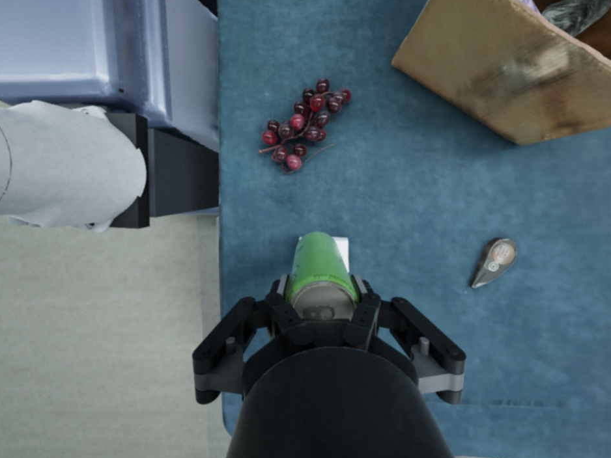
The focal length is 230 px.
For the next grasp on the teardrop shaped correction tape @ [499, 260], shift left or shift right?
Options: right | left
right
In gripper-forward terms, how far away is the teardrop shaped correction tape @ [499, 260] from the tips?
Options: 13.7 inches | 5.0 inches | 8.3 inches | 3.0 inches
5.0 inches
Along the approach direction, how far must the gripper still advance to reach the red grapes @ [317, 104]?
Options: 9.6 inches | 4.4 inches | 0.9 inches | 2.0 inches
4.4 inches
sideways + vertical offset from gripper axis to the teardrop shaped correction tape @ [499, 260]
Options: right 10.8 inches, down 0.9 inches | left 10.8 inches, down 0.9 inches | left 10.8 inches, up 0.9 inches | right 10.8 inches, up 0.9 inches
right 10.8 inches, down 0.9 inches
